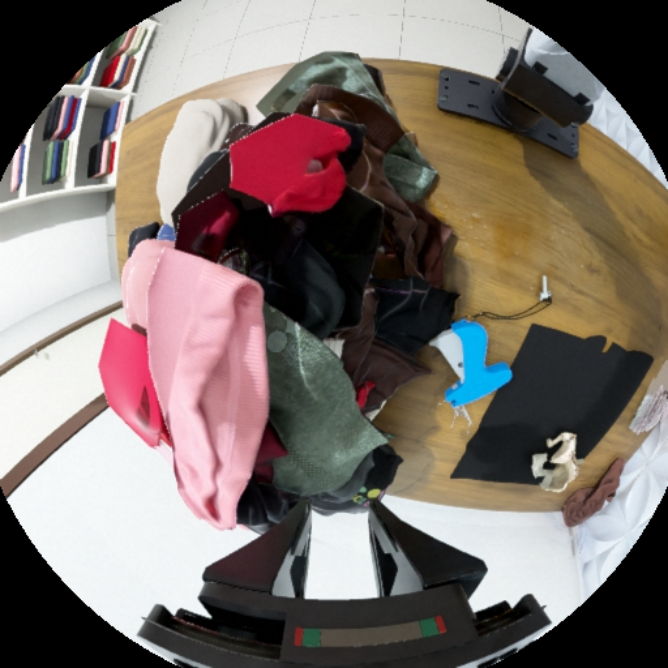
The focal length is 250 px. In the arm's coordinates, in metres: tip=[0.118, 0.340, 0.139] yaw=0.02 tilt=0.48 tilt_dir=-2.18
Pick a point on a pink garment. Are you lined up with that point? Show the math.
Pink garment: at (214, 308)
Spot straight below the gripper: (390, 337)
Error right in the image ≈ -0.090 m
Error up in the image ≈ 0.090 m
Image right, in the arm's axes = (cos(yaw), sin(yaw)) = (cos(0.02), sin(0.02)) = (1.000, 0.020)
Image up, in the arm's axes = (-sin(yaw), cos(yaw)) = (-0.020, 1.000)
Move = error right × image right + error up × image up = -0.090 × (1.000, 0.020) + 0.090 × (-0.020, 1.000) = (-0.092, 0.088) m
Target = tip + move = (0.118, 0.340) + (-0.092, 0.088) = (0.026, 0.428) m
Distance to move = √((-0.092)² + 0.088²) = 0.127 m
Lined up (within 0.02 m)? 0.127 ≥ 0.02, so no
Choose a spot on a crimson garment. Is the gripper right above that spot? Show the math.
Crimson garment: at (269, 166)
Spot straight below the gripper: (390, 337)
Error right in the image ≈ -0.061 m
Error up in the image ≈ 0.169 m
Image right, in the arm's axes = (cos(yaw), sin(yaw)) = (cos(0.02), sin(0.02)) = (1.000, 0.020)
Image up, in the arm's axes = (-sin(yaw), cos(yaw)) = (-0.020, 1.000)
Move = error right × image right + error up × image up = -0.061 × (1.000, 0.020) + 0.169 × (-0.020, 1.000) = (-0.064, 0.168) m
Target = tip + move = (0.118, 0.340) + (-0.064, 0.168) = (0.054, 0.508) m
Distance to move = √((-0.064)² + 0.168²) = 0.180 m
Lined up (within 0.02 m)? 0.180 ≥ 0.02, so no
